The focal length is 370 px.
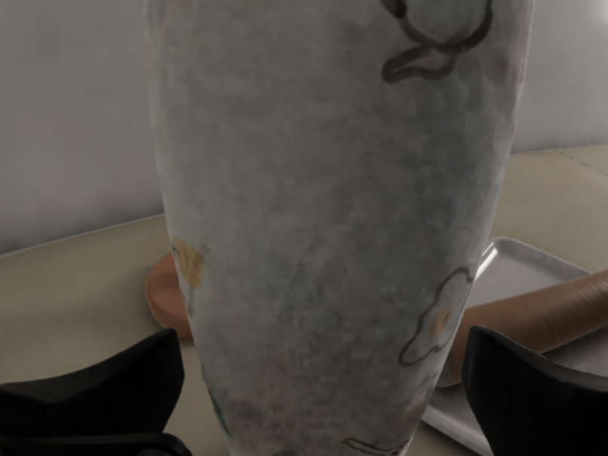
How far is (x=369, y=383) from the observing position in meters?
0.07

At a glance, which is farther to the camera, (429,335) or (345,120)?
(429,335)

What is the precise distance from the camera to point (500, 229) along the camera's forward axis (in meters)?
0.42

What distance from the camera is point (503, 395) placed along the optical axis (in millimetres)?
88

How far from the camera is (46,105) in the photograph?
34.8 cm

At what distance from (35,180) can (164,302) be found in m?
0.26

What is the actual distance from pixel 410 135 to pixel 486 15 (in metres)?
0.02

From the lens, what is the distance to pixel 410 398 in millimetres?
81

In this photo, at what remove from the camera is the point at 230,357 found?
76mm

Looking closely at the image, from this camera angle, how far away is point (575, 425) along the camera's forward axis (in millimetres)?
55

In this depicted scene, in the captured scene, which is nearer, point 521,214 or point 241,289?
point 241,289

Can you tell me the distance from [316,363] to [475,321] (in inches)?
7.44

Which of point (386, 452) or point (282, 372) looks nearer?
point (282, 372)

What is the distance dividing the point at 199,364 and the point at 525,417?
0.773 ft

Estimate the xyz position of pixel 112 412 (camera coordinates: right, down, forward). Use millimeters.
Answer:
(-47, 44, 74)

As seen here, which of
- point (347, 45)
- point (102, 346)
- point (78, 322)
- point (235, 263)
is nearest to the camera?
point (347, 45)

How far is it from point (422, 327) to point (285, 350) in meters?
0.03

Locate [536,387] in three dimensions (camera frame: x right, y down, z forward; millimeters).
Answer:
(57, 39, 73)

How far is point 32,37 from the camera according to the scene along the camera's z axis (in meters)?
0.30

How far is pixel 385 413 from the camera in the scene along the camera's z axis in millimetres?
80

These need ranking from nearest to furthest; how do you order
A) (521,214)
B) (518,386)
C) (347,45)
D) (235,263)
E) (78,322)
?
(347,45) < (235,263) < (518,386) < (78,322) < (521,214)

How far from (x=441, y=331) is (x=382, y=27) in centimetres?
6.0

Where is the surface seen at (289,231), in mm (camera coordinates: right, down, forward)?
(-2, 0, 54)
